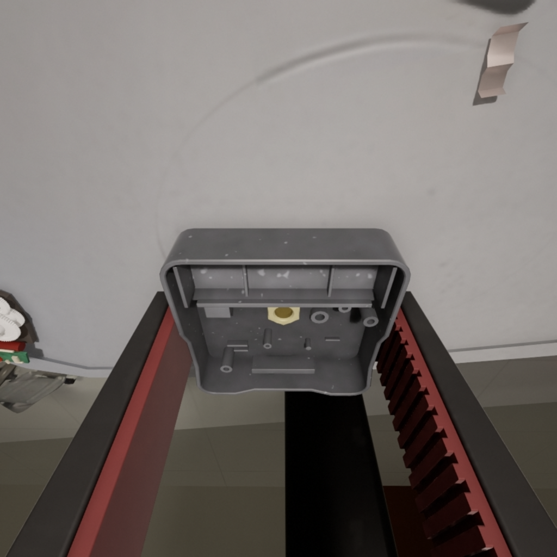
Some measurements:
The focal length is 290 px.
Between the spot at [322, 514] and the dark grey plastic housing at pixel [233, 338], the lens is nearest to the dark grey plastic housing at pixel [233, 338].
Looking at the spot at [280, 195] and the spot at [308, 524], what sits nearer the lens is the spot at [280, 195].
Taking the spot at [6, 85] as the reference, the spot at [51, 317] is farther away by fifty millimetres.
The distance between the lens and the spot at [261, 190] is eighty-two millimetres.
In camera coordinates, the spot at [304, 296] has a depth of seventy-eight millimetres.
The dark grey plastic housing at pixel [233, 338] and the spot at [6, 85] are eighty-six millimetres apart.
